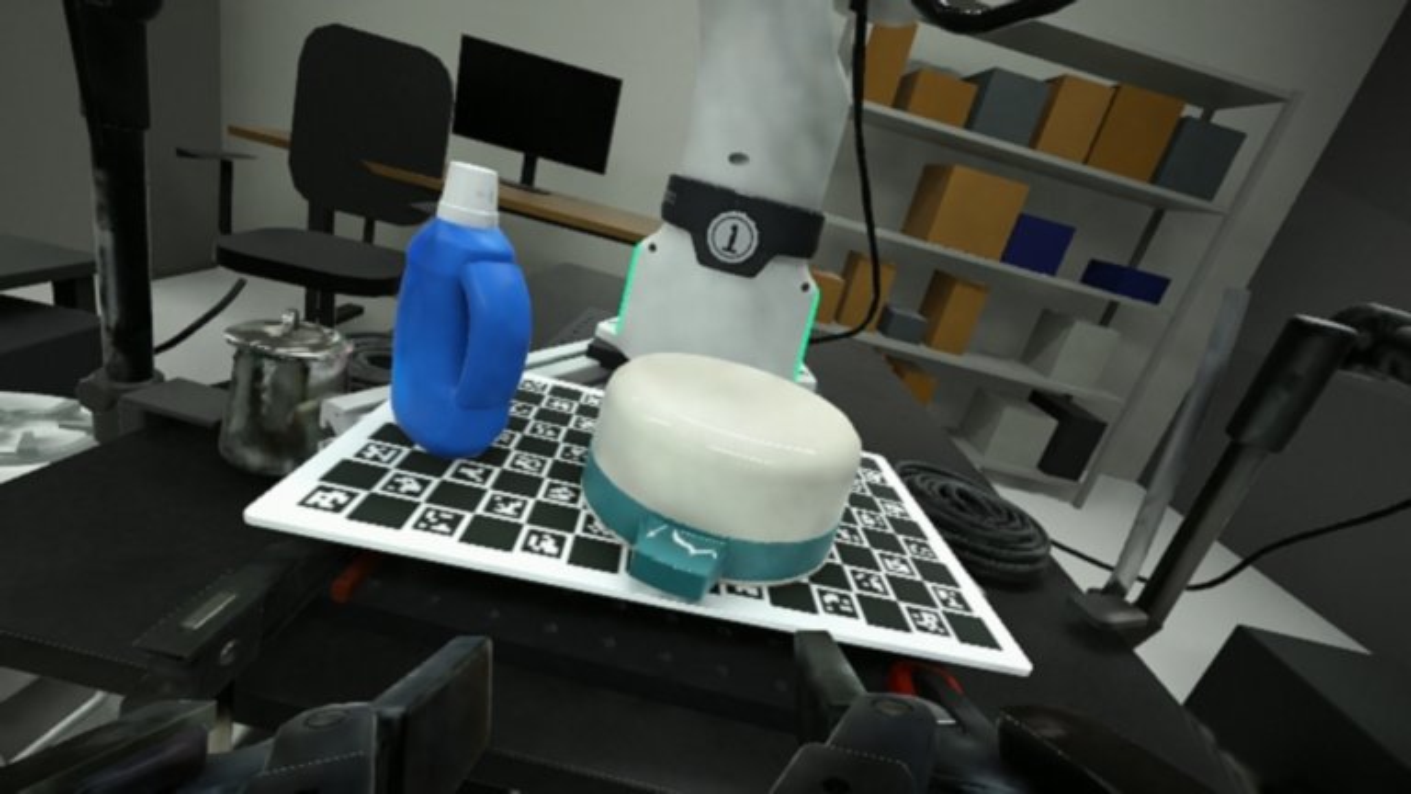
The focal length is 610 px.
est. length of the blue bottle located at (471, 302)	10.1 cm
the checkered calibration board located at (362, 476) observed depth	24.8 cm
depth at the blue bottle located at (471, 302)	24.5 cm
